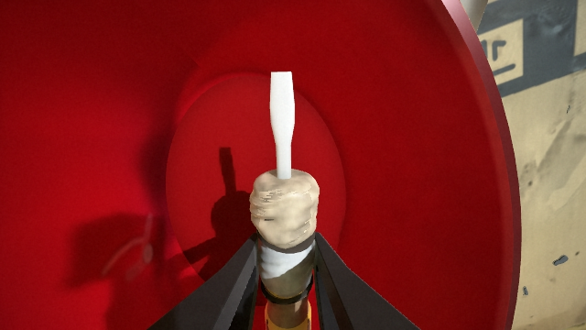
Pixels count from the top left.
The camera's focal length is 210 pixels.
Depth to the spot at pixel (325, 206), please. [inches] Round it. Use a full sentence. Along the camera's viewing axis, the spot at pixel (325, 206) is 6 in out.
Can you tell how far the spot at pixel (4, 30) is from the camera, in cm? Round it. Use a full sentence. The camera sees the spot at pixel (4, 30) at a depth of 5 cm.
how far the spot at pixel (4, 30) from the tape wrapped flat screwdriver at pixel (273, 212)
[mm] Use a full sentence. A string stretched from the spot at pixel (4, 30) to the tape wrapped flat screwdriver at pixel (273, 212) would measure 81 mm.
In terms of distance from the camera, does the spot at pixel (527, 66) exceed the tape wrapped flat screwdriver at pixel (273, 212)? Yes.
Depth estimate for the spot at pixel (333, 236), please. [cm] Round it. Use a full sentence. The spot at pixel (333, 236) lies at roughly 16 cm from the camera.
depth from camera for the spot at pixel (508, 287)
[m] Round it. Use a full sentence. The distance from the camera to the spot at pixel (508, 287) is 0.06 m.
